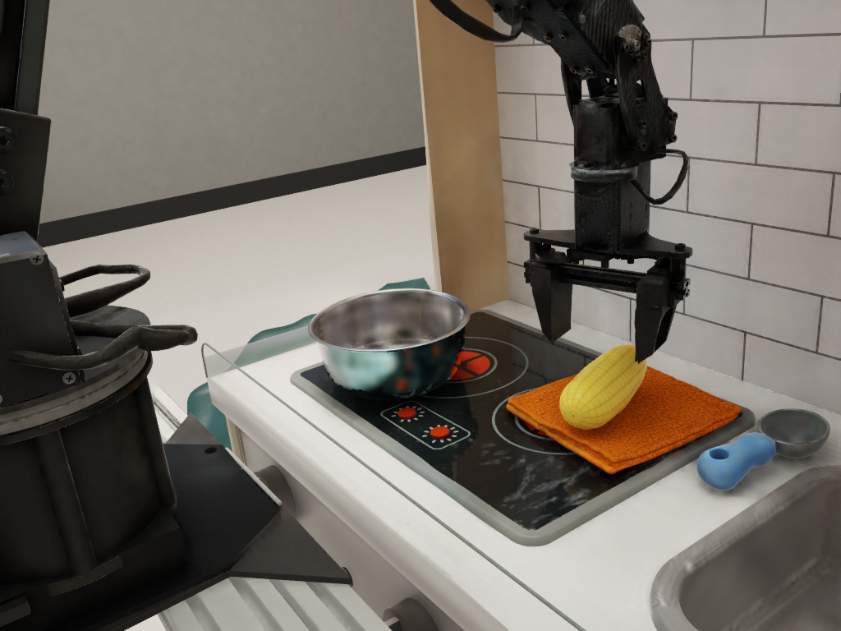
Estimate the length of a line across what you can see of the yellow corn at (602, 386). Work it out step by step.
Real span: about 3.4 cm
Edge pixels: (585, 366), (623, 409)
Apparent span = sqrt((623 - 585)^2 + (409 - 366)^2) = 57 px
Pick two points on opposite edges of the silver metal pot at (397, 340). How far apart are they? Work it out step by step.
Real span: about 10.2 cm
Edge pixels: (317, 344), (464, 344)
Apparent span = 464 - 317 = 147 px
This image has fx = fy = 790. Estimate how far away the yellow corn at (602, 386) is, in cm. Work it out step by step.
Depth = focal length * real span / apparent span = 790 * 3.4 / 57 = 47.1 cm
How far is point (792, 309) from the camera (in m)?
0.489
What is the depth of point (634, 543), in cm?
38.8
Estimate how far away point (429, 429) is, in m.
0.504
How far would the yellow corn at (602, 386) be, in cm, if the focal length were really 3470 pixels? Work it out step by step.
Depth = focal length * real span / apparent span = 3470 * 3.4 / 57 = 207.0 cm
